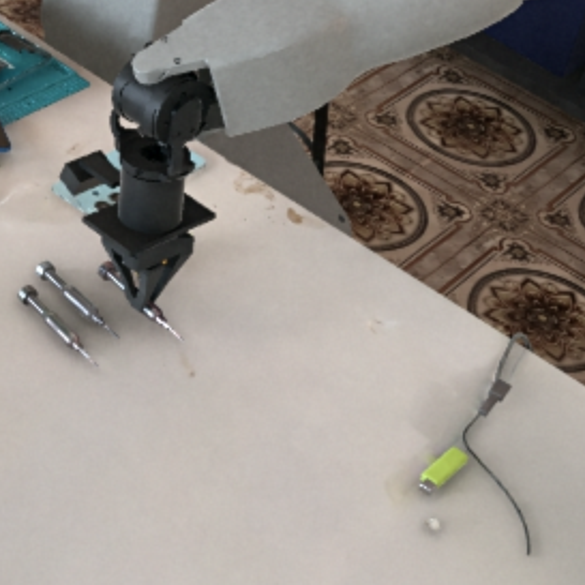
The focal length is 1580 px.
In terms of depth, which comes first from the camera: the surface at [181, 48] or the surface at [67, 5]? surface at [181, 48]
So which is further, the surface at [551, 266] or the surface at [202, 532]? surface at [551, 266]
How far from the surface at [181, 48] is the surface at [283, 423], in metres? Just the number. 0.35
